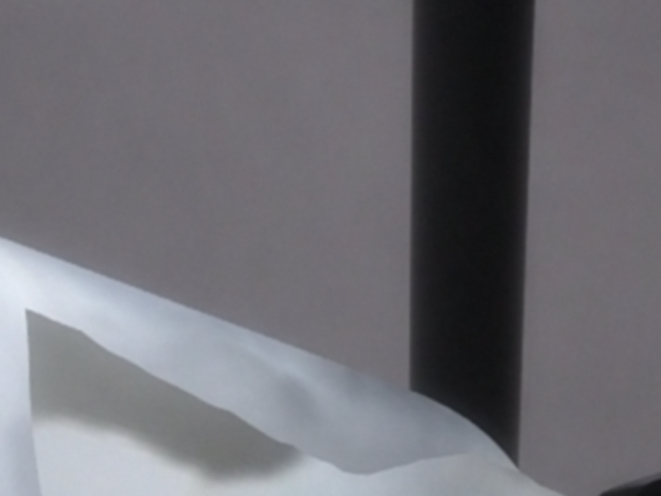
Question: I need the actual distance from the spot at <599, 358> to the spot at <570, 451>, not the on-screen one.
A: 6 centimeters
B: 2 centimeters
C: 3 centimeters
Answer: C

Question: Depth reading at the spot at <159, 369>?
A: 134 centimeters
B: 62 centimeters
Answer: B

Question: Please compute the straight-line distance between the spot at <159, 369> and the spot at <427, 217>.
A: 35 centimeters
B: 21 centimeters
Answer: B

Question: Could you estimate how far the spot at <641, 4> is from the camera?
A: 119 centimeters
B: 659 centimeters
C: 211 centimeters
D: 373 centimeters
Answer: A

